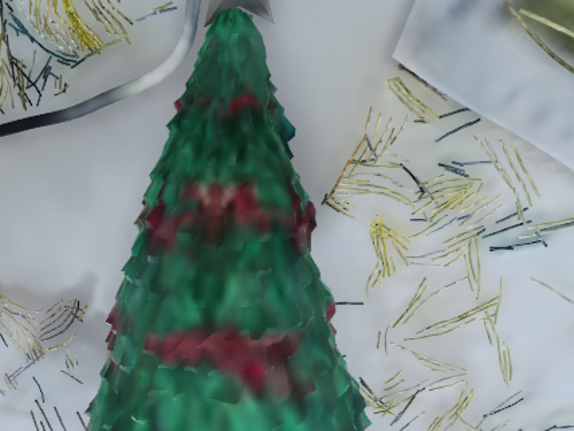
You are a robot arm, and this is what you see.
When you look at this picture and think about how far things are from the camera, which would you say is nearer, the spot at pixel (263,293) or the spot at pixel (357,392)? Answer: spot at pixel (263,293)
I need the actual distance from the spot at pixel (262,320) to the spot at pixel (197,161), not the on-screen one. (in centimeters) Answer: 4.7
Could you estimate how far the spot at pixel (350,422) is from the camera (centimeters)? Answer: 11.2
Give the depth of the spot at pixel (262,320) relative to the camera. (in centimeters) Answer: 10.1
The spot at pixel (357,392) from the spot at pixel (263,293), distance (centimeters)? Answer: 4.8
